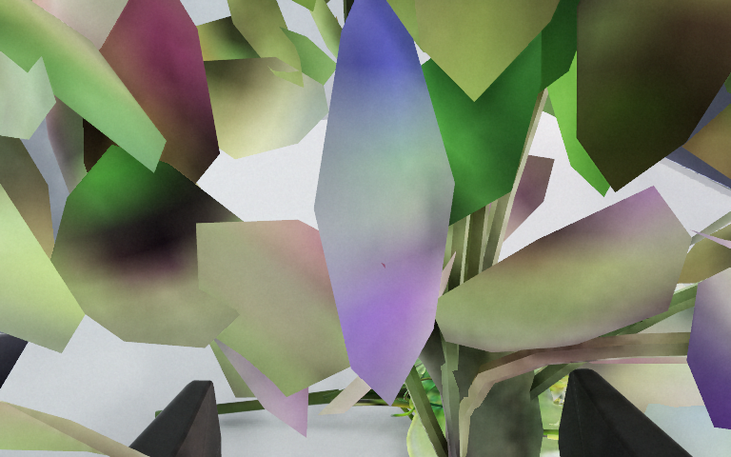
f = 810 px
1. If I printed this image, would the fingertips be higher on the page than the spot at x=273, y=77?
No.
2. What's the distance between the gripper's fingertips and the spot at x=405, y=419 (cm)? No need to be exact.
32 centimeters away.
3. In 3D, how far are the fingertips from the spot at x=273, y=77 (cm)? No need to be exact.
That's about 5 centimeters.
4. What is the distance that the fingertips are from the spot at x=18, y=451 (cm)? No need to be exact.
It's 35 centimeters.
